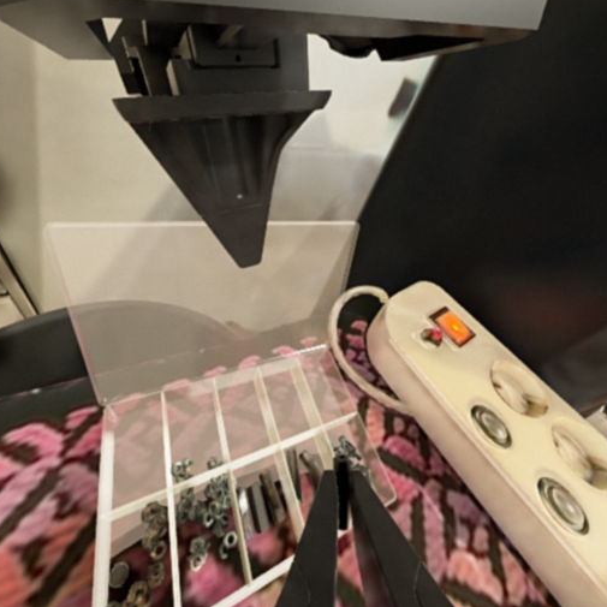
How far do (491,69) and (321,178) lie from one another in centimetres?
35.9

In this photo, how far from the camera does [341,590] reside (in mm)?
145

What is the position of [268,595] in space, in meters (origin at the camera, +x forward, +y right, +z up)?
(0.137, -0.015, -0.127)

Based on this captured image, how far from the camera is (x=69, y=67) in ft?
0.898

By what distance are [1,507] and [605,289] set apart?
0.361 meters

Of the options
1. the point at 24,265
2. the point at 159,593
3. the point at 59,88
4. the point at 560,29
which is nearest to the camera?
the point at 159,593

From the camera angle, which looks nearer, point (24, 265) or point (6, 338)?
point (6, 338)

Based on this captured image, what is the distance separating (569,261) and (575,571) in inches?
7.03

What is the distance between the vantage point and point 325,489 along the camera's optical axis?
9.7cm

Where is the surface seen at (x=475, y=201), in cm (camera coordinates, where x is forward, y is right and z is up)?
(22.8, 15.5, 9.5)

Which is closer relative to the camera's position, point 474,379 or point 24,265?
point 474,379

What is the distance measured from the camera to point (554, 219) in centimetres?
18.8

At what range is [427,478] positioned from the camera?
0.620 ft

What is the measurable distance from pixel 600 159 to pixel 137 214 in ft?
1.757

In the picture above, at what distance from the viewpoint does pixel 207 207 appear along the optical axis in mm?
98

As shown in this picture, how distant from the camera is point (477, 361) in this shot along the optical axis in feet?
0.652

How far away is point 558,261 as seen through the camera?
7.60 inches

